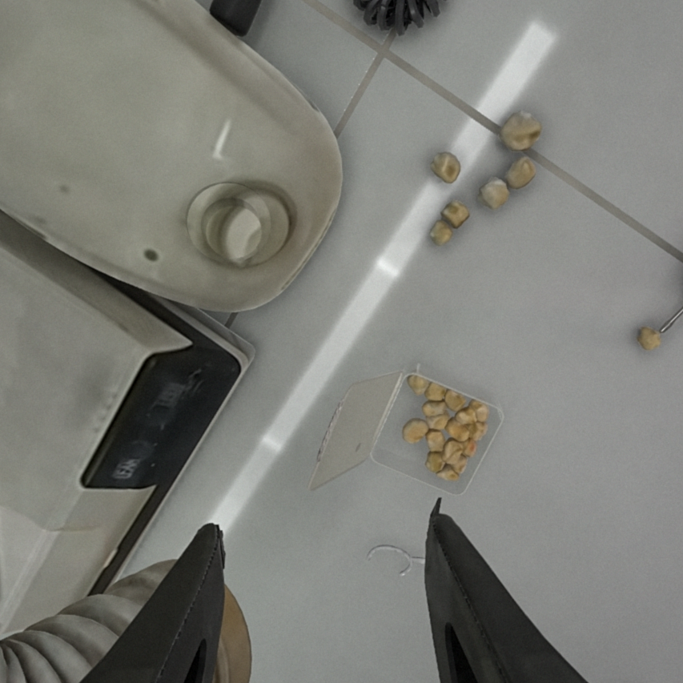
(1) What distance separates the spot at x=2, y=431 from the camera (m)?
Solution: Roughly 0.215 meters.
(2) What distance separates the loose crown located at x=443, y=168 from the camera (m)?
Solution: Roughly 0.212 meters.
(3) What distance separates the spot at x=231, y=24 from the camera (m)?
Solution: Roughly 0.196 meters.
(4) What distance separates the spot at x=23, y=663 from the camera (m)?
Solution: Roughly 0.118 meters.
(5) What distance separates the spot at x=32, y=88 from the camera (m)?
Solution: Roughly 0.156 meters.
